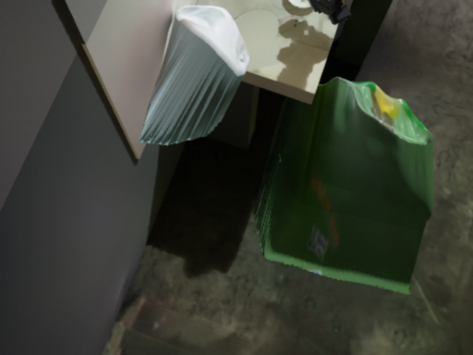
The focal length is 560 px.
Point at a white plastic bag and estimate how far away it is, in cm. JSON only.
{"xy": [195, 40], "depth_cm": 162.6}
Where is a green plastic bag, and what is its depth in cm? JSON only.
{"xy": [376, 201], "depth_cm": 206.3}
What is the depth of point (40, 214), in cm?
120.3
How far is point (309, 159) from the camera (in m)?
2.029
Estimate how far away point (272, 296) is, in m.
2.328
